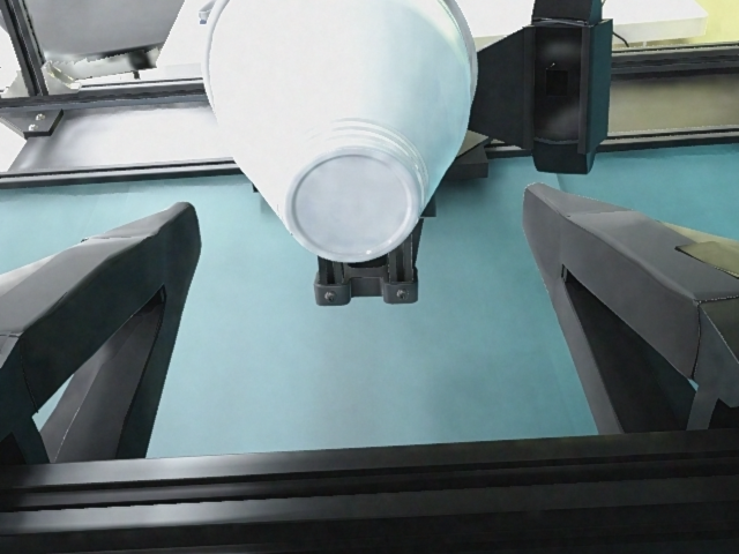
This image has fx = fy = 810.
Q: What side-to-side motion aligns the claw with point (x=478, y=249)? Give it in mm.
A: Right: 88 millimetres
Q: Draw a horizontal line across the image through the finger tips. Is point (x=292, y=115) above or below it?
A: Above
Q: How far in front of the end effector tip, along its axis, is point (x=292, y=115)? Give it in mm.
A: 29 millimetres
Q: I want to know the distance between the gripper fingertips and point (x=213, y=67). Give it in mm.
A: 85 millimetres
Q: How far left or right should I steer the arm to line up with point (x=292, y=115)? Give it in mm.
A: Left: 15 millimetres
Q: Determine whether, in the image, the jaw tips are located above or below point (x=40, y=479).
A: Above
